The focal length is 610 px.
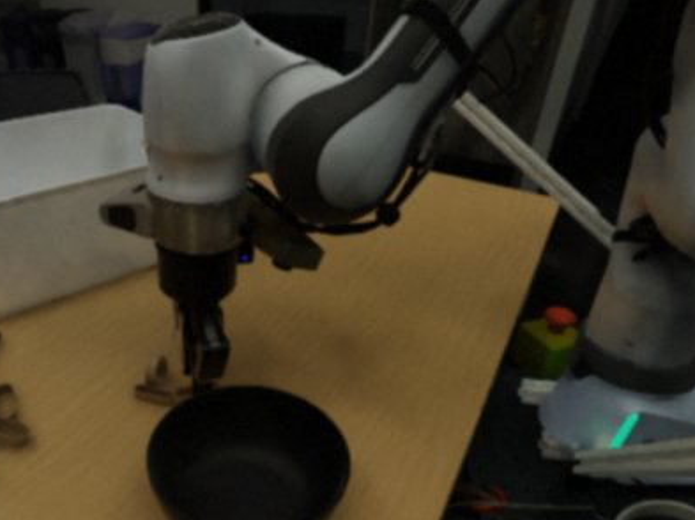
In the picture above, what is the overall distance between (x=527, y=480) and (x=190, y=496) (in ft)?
1.464

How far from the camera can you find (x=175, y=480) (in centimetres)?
51.3

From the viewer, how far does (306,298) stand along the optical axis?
84.1cm

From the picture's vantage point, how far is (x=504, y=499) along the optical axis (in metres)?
0.731

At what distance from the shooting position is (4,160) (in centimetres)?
89.5

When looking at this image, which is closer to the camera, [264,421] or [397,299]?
[264,421]

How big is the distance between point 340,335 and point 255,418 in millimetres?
224

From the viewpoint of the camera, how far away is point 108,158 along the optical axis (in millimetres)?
1040

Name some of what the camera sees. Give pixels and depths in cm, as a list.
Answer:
- black bowl (280, 460): 56.3 cm

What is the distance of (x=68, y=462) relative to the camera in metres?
0.526

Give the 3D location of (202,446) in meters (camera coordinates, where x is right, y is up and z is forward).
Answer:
(-0.139, -0.177, 0.549)

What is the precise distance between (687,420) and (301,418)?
0.464m

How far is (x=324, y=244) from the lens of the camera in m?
0.988

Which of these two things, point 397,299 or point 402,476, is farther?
point 397,299

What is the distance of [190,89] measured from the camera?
1.445 ft

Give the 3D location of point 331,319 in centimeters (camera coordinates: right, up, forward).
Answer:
(-2.6, -7.9, 80.2)

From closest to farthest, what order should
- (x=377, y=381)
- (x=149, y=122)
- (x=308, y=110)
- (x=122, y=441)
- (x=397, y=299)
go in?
1. (x=308, y=110)
2. (x=149, y=122)
3. (x=122, y=441)
4. (x=377, y=381)
5. (x=397, y=299)

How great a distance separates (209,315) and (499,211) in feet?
2.494
